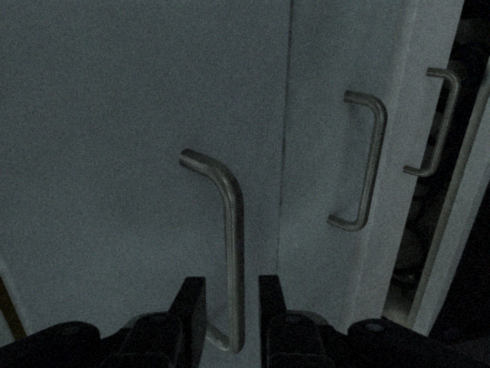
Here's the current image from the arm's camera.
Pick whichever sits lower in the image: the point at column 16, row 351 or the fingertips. the point at column 16, row 351
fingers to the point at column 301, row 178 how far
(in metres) approximately 0.117 metres
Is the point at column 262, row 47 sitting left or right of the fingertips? right
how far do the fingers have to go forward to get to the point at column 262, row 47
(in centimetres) approximately 3.3 centimetres
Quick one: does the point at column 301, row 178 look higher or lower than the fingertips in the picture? higher
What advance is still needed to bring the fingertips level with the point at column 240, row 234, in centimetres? approximately 0.7 centimetres
